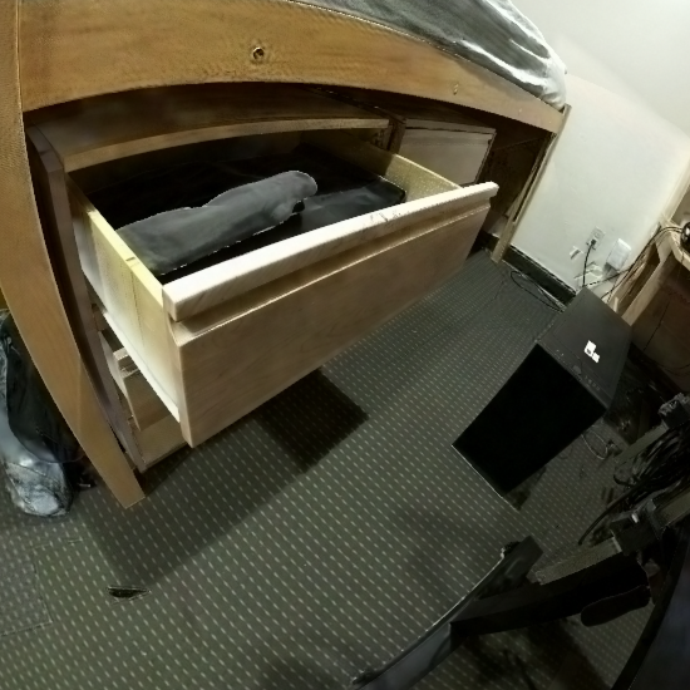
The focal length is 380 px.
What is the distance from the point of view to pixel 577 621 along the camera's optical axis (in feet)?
2.49

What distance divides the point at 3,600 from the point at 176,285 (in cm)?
92.9

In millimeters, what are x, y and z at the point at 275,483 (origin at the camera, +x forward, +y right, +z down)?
(893, -170, 349)

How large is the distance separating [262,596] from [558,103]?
6.837 ft

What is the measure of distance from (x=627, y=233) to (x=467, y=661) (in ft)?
6.50

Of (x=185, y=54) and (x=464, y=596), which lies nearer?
(x=185, y=54)

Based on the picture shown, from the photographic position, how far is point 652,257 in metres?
1.41

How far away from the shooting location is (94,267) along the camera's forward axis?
38.8cm

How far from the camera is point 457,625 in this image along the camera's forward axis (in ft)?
2.10

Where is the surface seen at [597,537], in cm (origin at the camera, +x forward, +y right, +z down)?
(97.0, 87.1, 64.3)

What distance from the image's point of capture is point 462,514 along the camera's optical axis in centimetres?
95.1

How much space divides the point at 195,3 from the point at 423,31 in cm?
43.4

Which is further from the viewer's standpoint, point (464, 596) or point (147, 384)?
point (464, 596)

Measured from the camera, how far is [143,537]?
700mm

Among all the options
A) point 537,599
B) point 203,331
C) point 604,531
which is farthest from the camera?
point 604,531

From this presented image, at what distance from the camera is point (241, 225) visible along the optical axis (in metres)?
0.42

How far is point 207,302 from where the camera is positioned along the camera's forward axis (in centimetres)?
24.4
